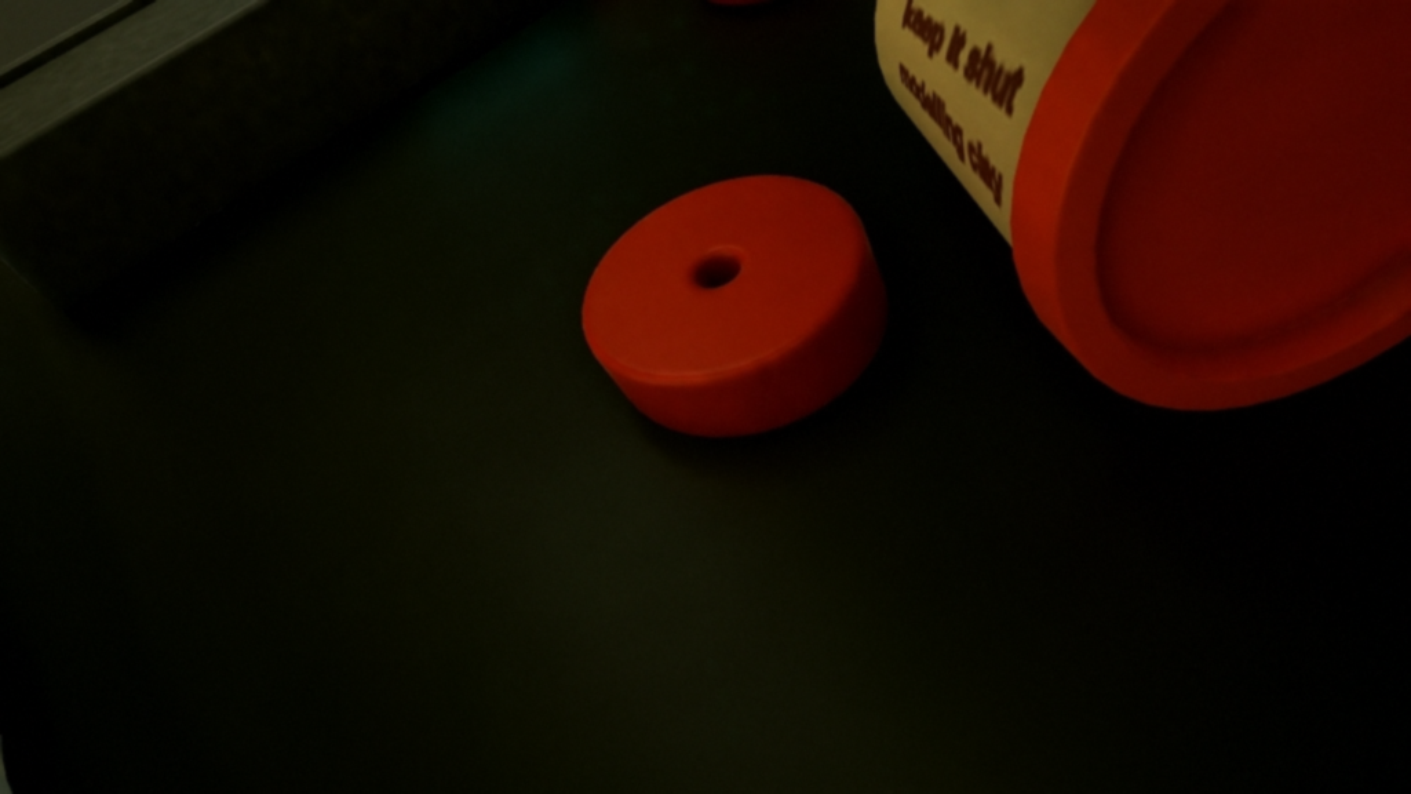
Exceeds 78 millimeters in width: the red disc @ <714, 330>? no
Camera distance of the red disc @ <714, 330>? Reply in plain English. From where the picture was taken, the red disc @ <714, 330> is about 105 millimeters away.
